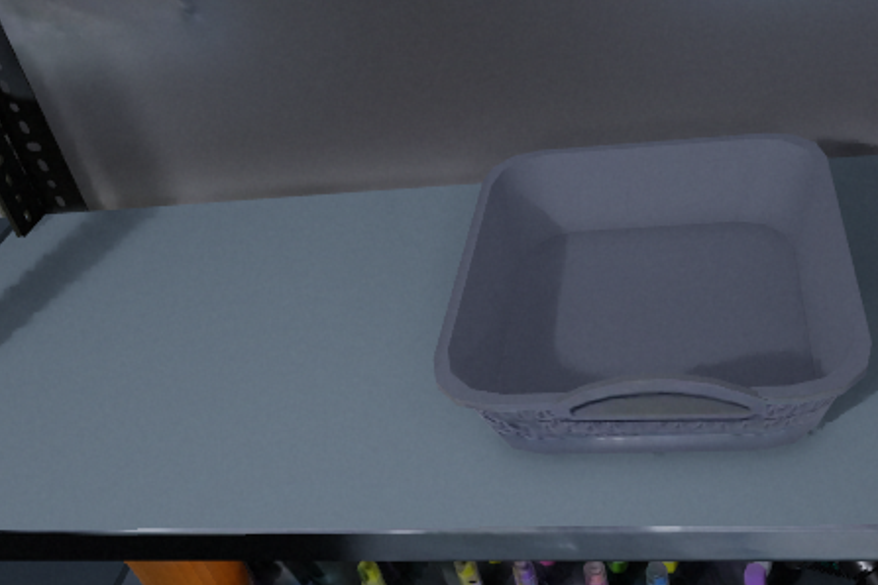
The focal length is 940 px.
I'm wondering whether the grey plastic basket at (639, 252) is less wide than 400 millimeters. yep
